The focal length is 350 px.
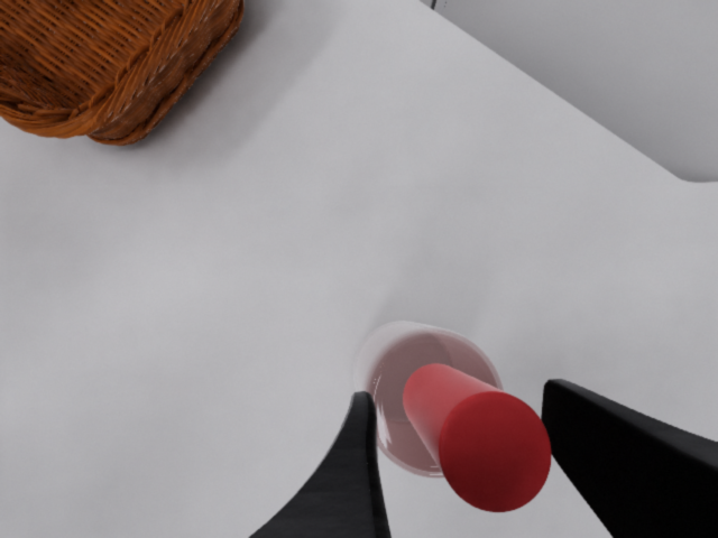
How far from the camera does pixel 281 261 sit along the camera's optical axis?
242 millimetres

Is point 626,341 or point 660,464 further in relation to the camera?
point 626,341

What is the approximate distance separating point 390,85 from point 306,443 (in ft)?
0.854

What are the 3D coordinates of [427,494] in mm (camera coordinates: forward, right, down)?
(223, 44, 144)

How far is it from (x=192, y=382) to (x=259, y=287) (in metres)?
0.075

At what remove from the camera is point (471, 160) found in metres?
0.256

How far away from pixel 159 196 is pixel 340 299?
147 millimetres

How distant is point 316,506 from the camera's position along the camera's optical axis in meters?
0.057

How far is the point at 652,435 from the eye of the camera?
7.7 centimetres

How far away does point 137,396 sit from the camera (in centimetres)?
22.6

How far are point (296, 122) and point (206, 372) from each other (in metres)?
0.186

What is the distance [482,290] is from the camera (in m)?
0.243

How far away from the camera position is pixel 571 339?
239mm

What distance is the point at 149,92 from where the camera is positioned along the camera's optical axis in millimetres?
222

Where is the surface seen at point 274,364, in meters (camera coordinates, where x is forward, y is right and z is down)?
(0.232, -0.056, 0.064)

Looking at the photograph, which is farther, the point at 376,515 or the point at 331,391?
the point at 331,391

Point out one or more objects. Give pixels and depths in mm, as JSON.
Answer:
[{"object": "red cylindrical block", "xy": [451, 415], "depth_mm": 85}]

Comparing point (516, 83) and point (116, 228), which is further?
point (516, 83)
